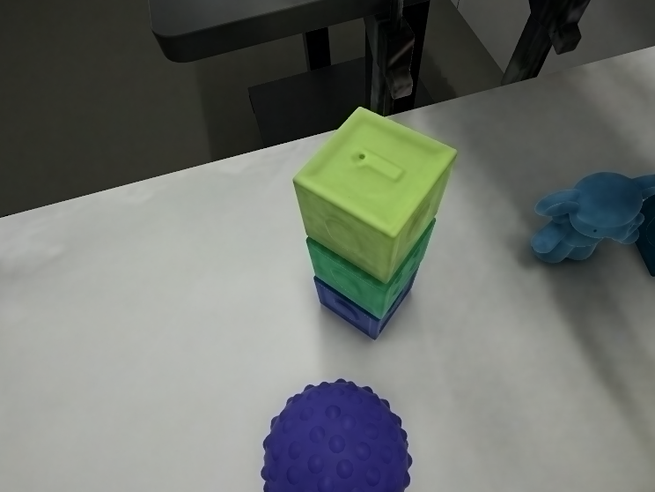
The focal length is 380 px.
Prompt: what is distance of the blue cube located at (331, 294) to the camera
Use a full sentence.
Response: The distance between the lens and the blue cube located at (331, 294) is 27.4 cm.

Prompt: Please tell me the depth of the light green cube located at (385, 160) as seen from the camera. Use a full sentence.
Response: The distance from the camera to the light green cube located at (385, 160) is 17.2 cm.

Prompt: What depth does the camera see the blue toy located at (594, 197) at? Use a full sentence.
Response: Relative to the camera, the blue toy located at (594, 197) sits at a depth of 24.3 cm.

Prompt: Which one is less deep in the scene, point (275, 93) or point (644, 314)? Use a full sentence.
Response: From the camera's viewpoint, the closer of point (275, 93) and point (644, 314) is point (644, 314).

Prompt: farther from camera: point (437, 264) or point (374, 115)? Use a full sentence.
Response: Between point (437, 264) and point (374, 115), the more distant from the lens is point (437, 264).

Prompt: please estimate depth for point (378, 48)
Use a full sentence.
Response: Judging by eye, point (378, 48) is 37.6 cm from the camera.

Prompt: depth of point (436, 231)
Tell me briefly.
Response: The camera sees point (436, 231) at a depth of 33.3 cm.

